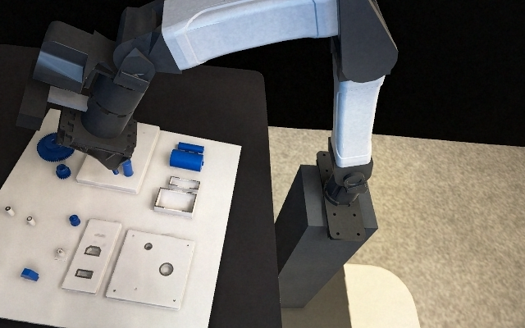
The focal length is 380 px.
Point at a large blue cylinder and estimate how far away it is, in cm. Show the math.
Location: (195, 159)
Edges: (170, 157), (203, 163)
Apparent size = √((203 - 170)² + (163 - 157)²) = 34 px
Physical size ≈ 6.0 cm
Depth = focal length · physical size / apparent size = 380 · 6.0 / 34 = 67.1 cm
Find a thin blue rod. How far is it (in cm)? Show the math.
Location: (181, 146)
Edges: (178, 145), (204, 150)
Apparent size = √((204 - 178)² + (150 - 145)²) = 26 px
Physical size ≈ 5.1 cm
Depth = focal length · physical size / apparent size = 380 · 5.1 / 26 = 74.5 cm
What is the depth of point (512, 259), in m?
1.783
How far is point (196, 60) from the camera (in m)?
0.426
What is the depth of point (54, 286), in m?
0.572
